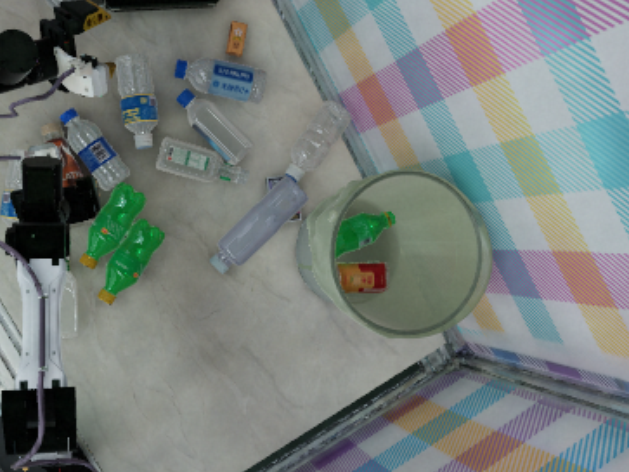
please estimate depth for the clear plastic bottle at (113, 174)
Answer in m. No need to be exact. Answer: 1.3 meters.
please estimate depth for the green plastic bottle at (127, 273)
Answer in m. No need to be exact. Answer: 1.3 meters.
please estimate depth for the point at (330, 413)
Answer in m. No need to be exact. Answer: 1.5 meters.
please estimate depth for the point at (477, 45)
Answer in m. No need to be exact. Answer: 1.0 meters.
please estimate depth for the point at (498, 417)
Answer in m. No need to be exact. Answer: 1.4 meters.
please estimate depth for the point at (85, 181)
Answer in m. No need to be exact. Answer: 1.2 meters.
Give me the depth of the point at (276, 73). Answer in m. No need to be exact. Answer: 1.5 meters.
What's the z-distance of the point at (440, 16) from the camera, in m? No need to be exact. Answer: 1.1 meters.
